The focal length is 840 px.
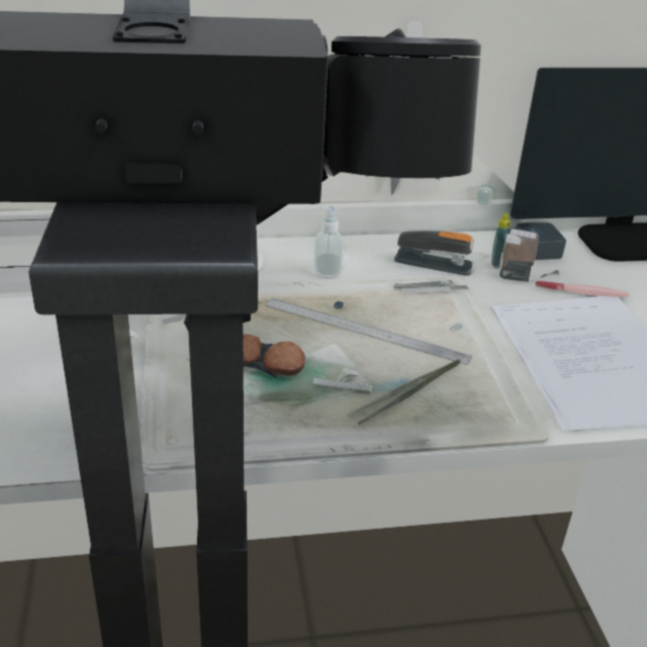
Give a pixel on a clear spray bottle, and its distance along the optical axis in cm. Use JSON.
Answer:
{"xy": [326, 256], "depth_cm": 135.5}

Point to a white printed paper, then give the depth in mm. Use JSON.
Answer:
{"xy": [585, 365], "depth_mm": 1199}

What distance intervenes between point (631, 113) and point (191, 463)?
95.7cm

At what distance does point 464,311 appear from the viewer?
1.30 metres

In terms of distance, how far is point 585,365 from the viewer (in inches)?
47.19

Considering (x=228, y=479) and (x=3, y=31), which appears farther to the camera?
(x=228, y=479)

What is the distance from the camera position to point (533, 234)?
4.493 feet

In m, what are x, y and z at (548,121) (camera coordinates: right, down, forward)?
(0.376, -0.338, 1.409)

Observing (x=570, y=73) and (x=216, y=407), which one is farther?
(x=570, y=73)

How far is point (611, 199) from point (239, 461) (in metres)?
1.06

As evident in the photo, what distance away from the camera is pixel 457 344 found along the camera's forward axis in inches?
48.14

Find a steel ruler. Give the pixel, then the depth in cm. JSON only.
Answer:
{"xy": [379, 334], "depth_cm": 123.3}

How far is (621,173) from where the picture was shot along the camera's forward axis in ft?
4.88

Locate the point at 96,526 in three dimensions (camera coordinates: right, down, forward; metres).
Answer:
(-0.196, 0.175, 0.727)

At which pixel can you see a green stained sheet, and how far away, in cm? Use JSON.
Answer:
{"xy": [315, 361], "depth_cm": 116.8}

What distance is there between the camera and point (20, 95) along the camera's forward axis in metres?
0.60

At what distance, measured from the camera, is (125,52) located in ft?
1.95

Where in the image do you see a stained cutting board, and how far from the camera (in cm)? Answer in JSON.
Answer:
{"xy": [272, 434], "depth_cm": 104.0}

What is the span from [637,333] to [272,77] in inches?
33.89

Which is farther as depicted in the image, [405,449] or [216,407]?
[405,449]

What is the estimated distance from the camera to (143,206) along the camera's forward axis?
0.65 meters

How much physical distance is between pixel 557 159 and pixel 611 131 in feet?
0.33
